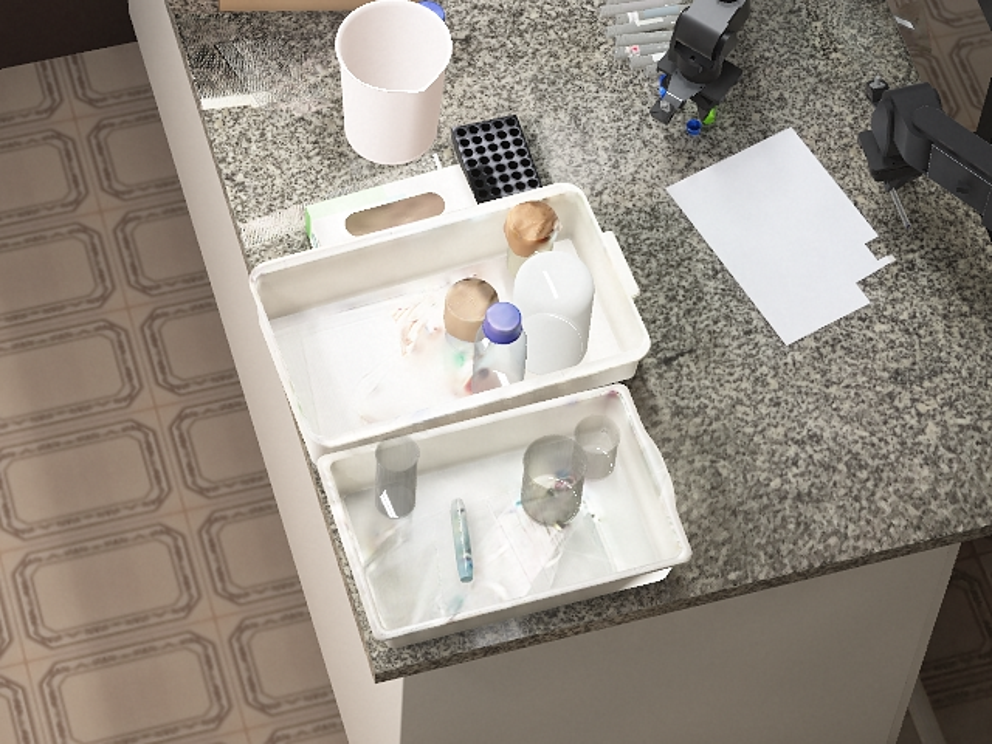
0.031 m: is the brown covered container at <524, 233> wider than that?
yes
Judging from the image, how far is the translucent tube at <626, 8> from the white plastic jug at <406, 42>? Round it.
The distance of the translucent tube at <626, 8> from the white plastic jug at <406, 42> is about 0.4 m.
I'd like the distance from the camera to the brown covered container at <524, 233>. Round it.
The estimated depth of the brown covered container at <524, 233> from the camera is 4.5 m.
